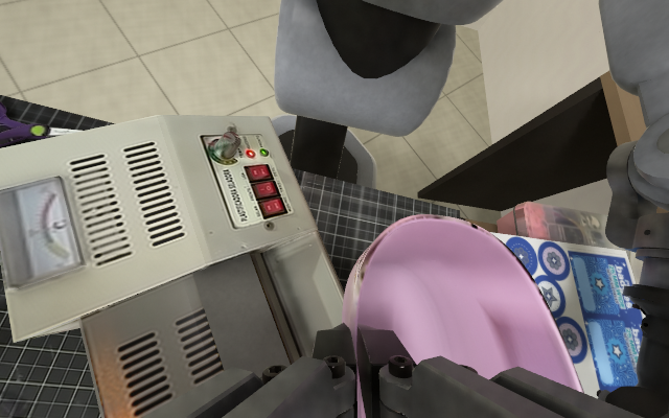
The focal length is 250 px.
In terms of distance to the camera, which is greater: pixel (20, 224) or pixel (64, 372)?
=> It's pixel (64, 372).
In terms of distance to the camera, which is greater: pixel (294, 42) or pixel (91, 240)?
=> It's pixel (294, 42).
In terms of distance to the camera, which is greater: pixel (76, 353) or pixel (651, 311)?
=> It's pixel (76, 353).
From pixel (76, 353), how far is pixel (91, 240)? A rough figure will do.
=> Roughly 0.15 m in a straight line.
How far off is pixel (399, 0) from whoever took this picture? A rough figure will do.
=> It's 0.17 m away.
